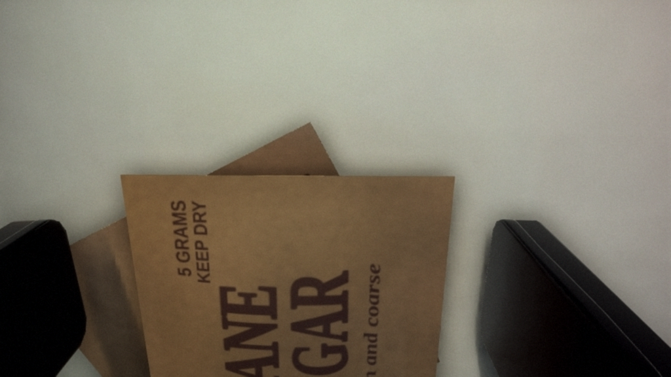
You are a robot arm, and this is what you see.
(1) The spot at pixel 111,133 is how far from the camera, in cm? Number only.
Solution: 7.8
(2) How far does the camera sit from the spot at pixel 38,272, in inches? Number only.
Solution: 2.5
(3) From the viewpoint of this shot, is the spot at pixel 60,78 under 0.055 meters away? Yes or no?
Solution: no
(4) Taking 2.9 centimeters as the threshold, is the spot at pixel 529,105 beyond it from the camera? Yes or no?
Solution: yes
